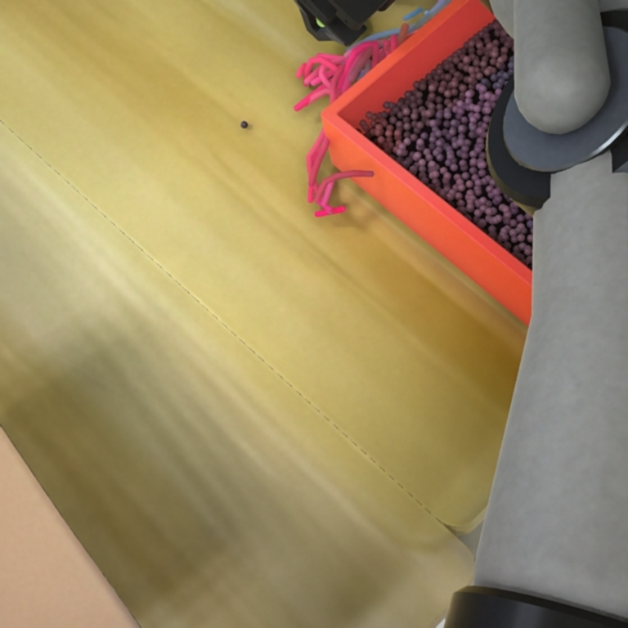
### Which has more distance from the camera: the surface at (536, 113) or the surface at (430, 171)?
My answer is the surface at (430, 171).

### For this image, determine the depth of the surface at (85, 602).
Somewhere near 56.6 cm.

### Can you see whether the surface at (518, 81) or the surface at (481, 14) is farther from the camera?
The surface at (481, 14) is the more distant one.

